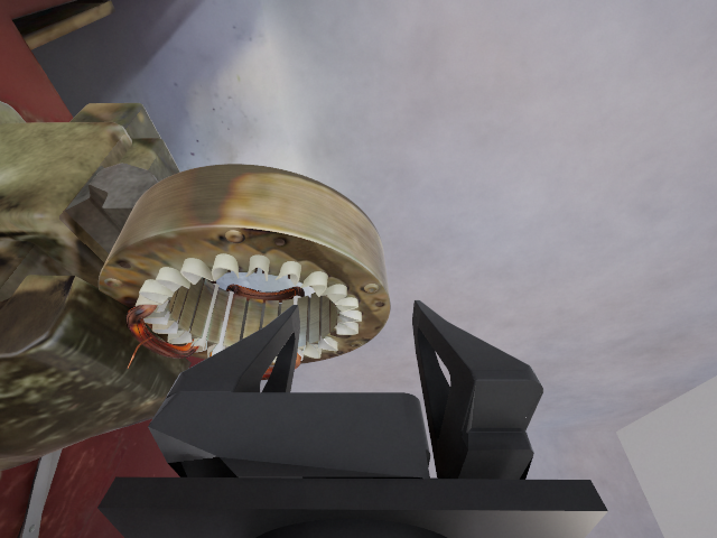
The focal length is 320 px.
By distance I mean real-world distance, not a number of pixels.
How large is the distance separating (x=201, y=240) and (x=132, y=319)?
62 millimetres

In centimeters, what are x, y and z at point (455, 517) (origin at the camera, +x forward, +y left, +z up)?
(6.6, -2.0, -5.1)

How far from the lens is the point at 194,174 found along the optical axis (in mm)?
138

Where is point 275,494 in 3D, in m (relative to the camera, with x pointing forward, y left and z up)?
(0.067, 0.017, -0.047)

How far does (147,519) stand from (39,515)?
0.335m

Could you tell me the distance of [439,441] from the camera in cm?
12.3

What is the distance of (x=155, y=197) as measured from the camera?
0.138 meters

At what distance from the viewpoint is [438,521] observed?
6.7 centimetres

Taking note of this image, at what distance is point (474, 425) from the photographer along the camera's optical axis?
0.099m

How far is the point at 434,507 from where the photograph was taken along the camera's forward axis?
0.065 m

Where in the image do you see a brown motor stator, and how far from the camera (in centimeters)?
(146, 266), 13.5 centimeters

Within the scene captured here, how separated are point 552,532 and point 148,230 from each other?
151 millimetres

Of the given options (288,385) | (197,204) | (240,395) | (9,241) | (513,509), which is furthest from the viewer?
(9,241)

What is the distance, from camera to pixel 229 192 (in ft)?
0.426

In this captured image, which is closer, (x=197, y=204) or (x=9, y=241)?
(x=197, y=204)

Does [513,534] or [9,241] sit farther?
[9,241]

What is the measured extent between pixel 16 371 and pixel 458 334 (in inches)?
6.63

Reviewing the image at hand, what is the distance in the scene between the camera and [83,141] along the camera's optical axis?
216mm
